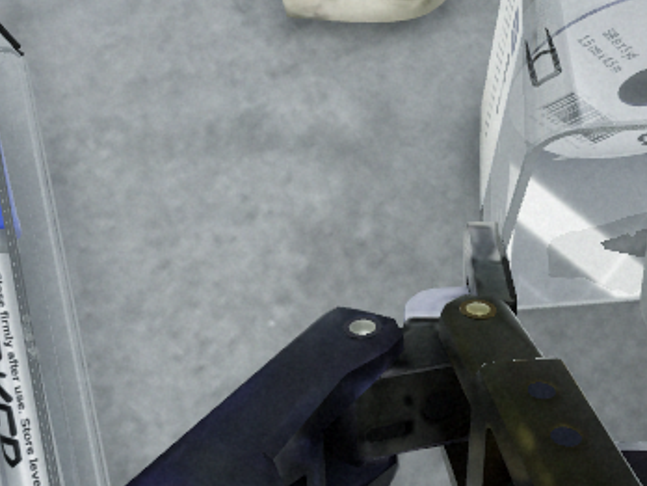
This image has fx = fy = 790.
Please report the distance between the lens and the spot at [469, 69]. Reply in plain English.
The spot at [469, 69] has a depth from the camera of 262 mm.
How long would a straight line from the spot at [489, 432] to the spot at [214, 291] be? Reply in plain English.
The distance from the spot at [489, 432] to the spot at [214, 291] is 156 mm.
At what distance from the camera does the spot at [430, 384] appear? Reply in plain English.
Looking through the camera, the spot at [430, 384] is about 121 mm away.
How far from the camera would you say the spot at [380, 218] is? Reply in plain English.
The camera's distance to the spot at [380, 218] comes out to 247 mm.
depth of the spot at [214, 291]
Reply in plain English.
From the lens, the spot at [214, 291] is about 246 mm away.
